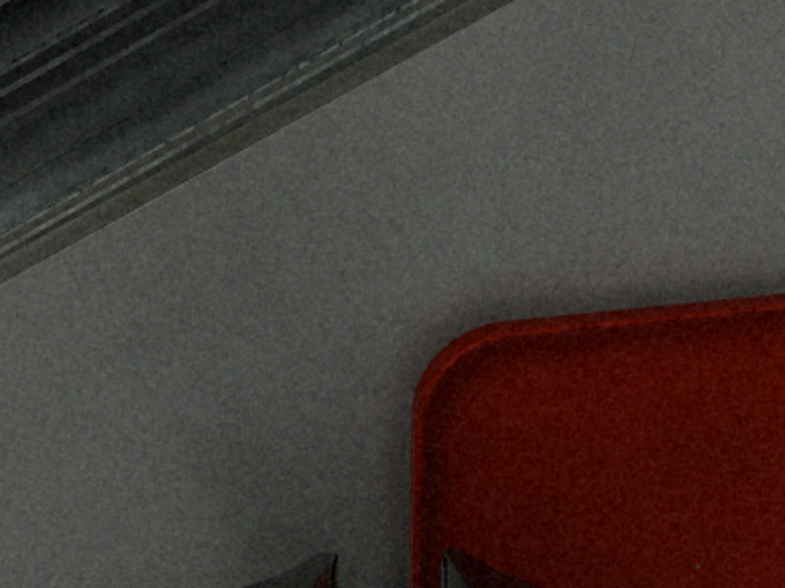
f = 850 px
1. In this image, is the point at (680, 550) less than 3 inches from the tips of the fingers?
No
